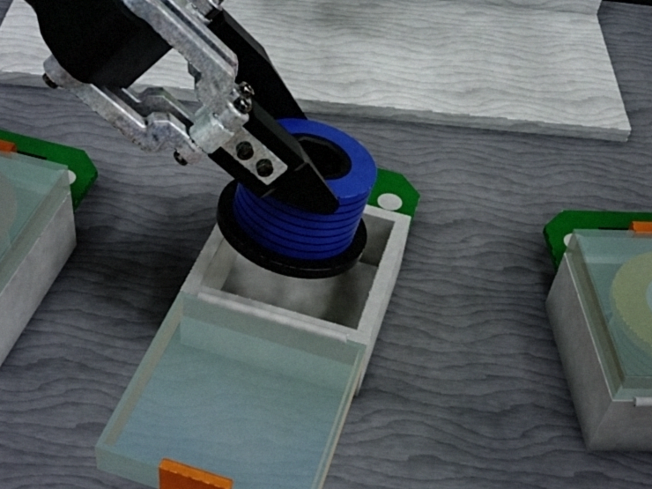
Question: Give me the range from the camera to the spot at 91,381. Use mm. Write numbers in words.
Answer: Three hundred ninety millimetres.

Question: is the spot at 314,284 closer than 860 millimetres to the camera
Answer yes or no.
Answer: Yes.

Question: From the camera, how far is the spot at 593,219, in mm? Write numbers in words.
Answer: Four hundred fifty-two millimetres.

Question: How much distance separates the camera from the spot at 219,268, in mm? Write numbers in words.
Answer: Four hundred fourteen millimetres.

